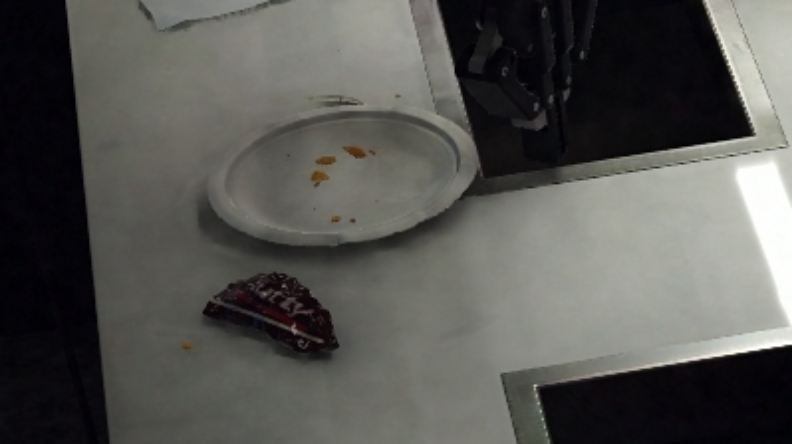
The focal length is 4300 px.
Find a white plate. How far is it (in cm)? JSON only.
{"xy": [397, 173], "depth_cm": 240.5}
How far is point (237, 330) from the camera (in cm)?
228.1
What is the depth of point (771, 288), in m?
2.270
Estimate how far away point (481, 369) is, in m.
2.226
